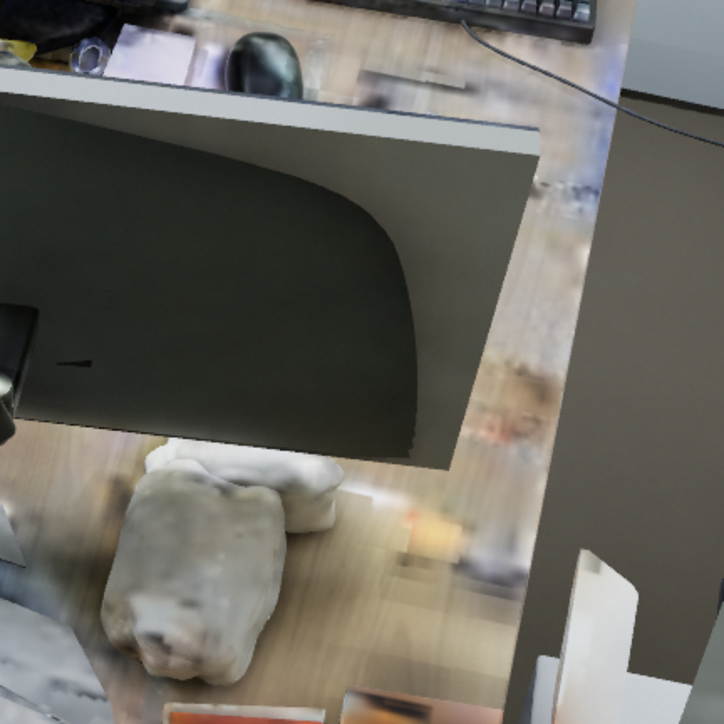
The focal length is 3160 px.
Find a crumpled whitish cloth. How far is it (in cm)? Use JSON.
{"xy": [225, 570], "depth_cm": 237.1}
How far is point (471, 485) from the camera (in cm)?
251.1
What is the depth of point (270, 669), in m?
2.37
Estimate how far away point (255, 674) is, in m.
2.37
